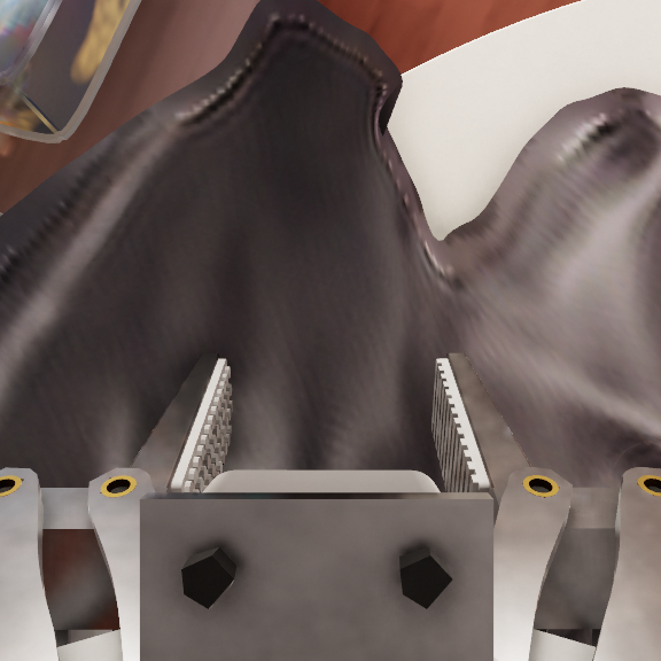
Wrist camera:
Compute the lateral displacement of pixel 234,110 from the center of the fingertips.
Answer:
left 2.6 centimeters
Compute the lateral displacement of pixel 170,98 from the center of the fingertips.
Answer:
left 4.2 centimeters
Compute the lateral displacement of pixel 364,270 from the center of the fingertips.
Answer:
right 0.9 centimeters
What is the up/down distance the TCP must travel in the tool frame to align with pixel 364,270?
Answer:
up 2.4 centimeters
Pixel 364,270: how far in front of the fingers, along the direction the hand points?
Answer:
approx. 2.9 centimeters
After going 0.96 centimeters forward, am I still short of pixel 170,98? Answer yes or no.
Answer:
yes
